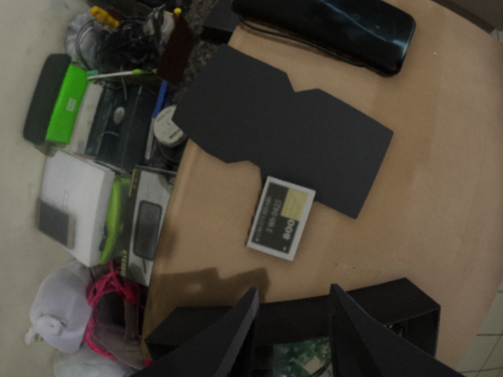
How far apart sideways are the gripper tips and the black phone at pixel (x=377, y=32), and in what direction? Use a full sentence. The left/right displacement of the black phone at pixel (x=377, y=32) relative to the tool tip is 6.4 cm right.
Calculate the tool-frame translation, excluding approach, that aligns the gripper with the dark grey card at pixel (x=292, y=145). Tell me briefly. Shift 0.2 cm left and 5.2 cm up.
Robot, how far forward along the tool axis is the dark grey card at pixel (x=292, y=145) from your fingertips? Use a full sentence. The forward offset of the dark grey card at pixel (x=292, y=145) from the gripper's fingertips along the approach axis is 8.5 cm.
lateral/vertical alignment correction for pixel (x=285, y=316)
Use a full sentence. In its own frame, the gripper should go toward pixel (x=285, y=316) by 0.4 cm left and 4.4 cm down.
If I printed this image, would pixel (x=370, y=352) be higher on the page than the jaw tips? No.
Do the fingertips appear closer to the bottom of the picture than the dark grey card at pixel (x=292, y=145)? Yes.
